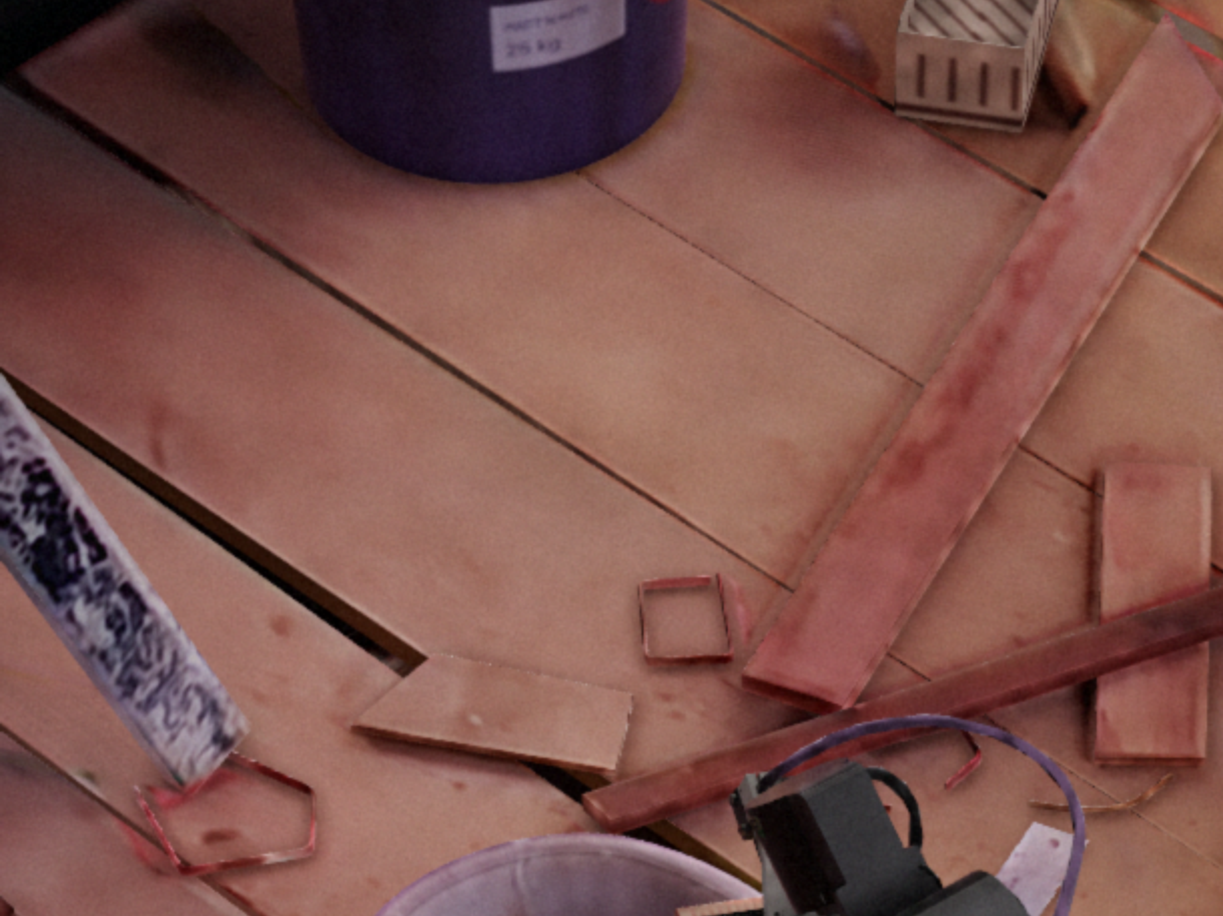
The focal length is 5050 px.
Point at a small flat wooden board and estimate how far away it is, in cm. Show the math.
Location: (562, 724)
Edge pixels: (390, 691), (625, 732)
Apparent span = √((625 - 390)² + (732 - 691)²) = 239 px
Real span ≈ 15.0 cm
Depth = focal length · real span / apparent span = 5050 · 15.0 / 239 = 316.9 cm
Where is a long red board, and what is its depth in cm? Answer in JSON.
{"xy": [1157, 113], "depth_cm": 348.5}
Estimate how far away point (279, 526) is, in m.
3.24
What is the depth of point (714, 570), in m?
3.21
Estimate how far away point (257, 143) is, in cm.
349.2
